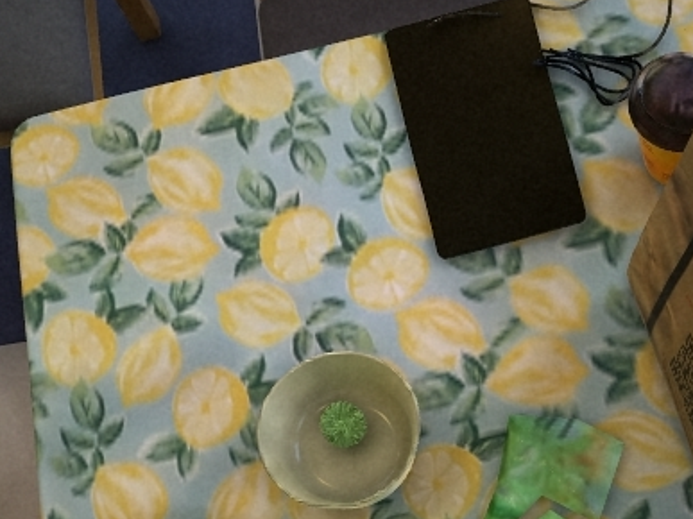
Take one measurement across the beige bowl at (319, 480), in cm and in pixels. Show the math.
Real size ≈ 14.6 cm
Edge pixels: (256, 430), (420, 430)
Size in the image = 420 - 256 = 164 px
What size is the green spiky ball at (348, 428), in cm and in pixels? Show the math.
Real size ≈ 4.2 cm
Edge pixels: (324, 412), (363, 438)
Size in the image = √((363 - 324)² + (438 - 412)²) = 47 px
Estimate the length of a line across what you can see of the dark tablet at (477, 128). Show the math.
Real size ≈ 15.0 cm
Edge pixels: (410, 146), (558, 107)
Size in the image = √((558 - 410)² + (146 - 107)²) = 153 px
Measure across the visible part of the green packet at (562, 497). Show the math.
Real size ≈ 9.6 cm
Edge pixels: (498, 479), (603, 509)
Size in the image = √((603 - 498)² + (509 - 479)²) = 109 px
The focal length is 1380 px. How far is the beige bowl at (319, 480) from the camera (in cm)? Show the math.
Depth = focal length × real size / size in the image = 1380 × 14.6 / 164 = 122.9 cm
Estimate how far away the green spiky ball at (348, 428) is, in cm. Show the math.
Depth = focal length × real size / size in the image = 1380 × 4.2 / 47 = 123.3 cm
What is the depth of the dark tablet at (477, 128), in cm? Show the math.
Depth = focal length × real size / size in the image = 1380 × 15.0 / 153 = 135.3 cm
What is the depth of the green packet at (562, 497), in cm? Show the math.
Depth = focal length × real size / size in the image = 1380 × 9.6 / 109 = 121.5 cm
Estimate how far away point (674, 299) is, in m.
1.14
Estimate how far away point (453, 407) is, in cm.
127.5
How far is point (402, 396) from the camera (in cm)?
124.5
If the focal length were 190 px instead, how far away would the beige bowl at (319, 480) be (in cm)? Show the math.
Depth = focal length × real size / size in the image = 190 × 14.6 / 164 = 16.9 cm
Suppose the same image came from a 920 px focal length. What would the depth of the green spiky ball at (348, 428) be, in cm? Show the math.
Depth = focal length × real size / size in the image = 920 × 4.2 / 47 = 82.2 cm
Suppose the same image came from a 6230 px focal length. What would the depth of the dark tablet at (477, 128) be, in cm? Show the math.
Depth = focal length × real size / size in the image = 6230 × 15.0 / 153 = 610.8 cm
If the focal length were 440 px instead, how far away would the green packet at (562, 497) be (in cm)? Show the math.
Depth = focal length × real size / size in the image = 440 × 9.6 / 109 = 38.8 cm
